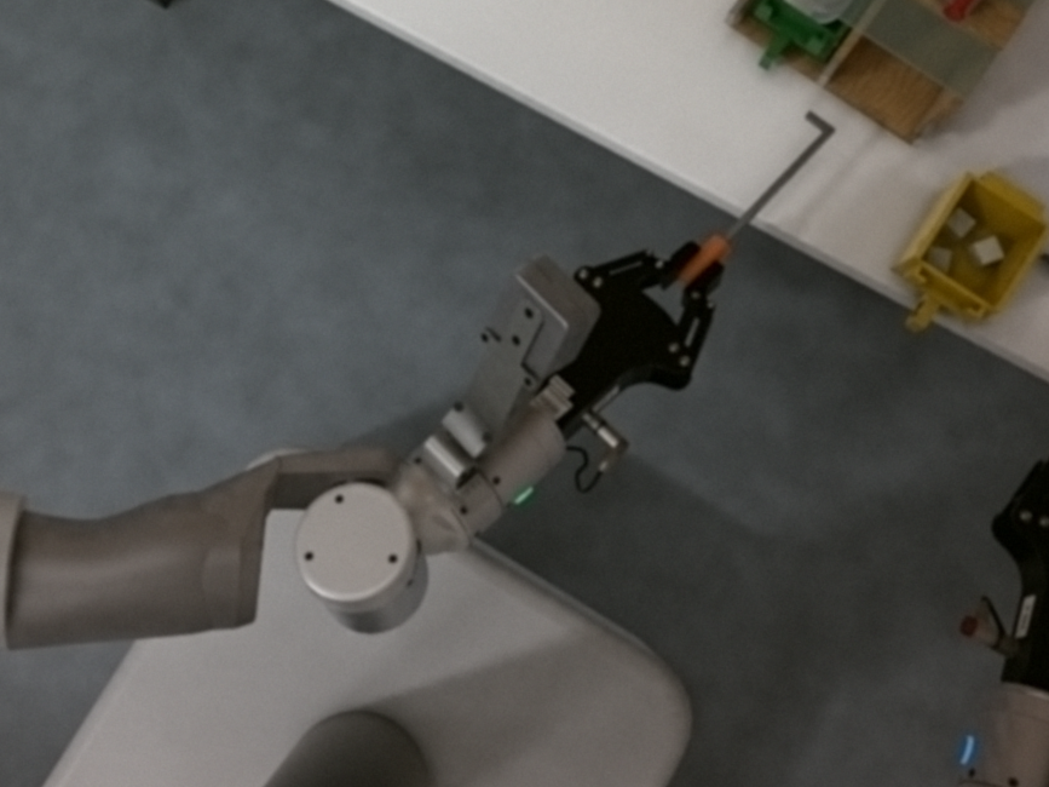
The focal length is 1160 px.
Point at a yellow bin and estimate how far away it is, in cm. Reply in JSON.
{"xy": [992, 199], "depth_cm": 71.5}
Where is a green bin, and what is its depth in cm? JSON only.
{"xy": [768, 12], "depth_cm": 73.5}
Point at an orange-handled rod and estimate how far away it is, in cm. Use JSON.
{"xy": [718, 245], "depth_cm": 69.8}
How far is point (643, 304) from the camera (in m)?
0.68
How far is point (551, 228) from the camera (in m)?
1.38
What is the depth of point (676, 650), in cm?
128.4
